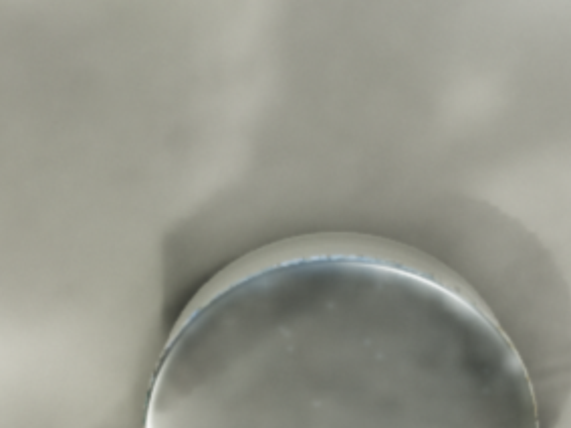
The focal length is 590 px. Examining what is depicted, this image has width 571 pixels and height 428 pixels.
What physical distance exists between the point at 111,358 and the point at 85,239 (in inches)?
0.89

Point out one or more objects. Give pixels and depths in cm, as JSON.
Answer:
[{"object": "silver lid", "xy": [321, 408], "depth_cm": 9.4}]

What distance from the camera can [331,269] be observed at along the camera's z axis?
88mm

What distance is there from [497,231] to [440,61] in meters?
0.030

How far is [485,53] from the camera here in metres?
0.092

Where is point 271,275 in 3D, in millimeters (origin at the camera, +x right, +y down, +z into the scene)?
(-2, 9, 89)

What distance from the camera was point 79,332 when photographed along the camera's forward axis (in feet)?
0.353

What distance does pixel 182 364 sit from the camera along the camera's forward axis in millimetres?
93

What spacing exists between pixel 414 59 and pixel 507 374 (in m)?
0.051

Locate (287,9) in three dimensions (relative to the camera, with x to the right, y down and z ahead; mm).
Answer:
(0, -32, 91)

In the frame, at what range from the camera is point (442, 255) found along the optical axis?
0.331ft

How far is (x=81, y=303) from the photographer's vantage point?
10.6cm

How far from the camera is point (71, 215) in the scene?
102 millimetres

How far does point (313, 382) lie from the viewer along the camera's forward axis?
9.3 cm
